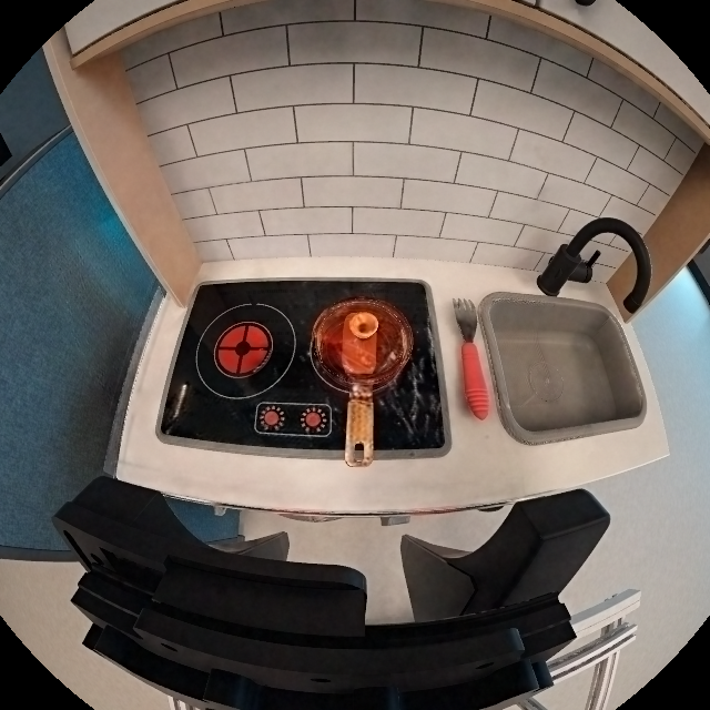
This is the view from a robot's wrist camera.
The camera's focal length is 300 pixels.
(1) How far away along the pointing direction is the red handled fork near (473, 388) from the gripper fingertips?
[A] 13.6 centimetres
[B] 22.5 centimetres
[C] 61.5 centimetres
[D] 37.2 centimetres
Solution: A
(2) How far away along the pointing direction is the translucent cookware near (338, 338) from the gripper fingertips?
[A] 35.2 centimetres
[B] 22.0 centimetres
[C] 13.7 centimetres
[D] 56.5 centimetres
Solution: C
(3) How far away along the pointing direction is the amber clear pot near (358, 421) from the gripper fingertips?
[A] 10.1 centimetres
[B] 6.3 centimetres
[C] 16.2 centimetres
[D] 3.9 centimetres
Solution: A
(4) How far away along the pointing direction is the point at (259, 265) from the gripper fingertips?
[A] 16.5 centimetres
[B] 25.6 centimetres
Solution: B
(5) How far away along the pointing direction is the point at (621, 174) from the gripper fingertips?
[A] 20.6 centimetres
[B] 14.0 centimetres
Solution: B
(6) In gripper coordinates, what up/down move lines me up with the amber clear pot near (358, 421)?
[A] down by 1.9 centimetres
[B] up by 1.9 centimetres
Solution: B
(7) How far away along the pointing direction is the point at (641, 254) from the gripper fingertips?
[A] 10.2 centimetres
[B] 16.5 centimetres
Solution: A
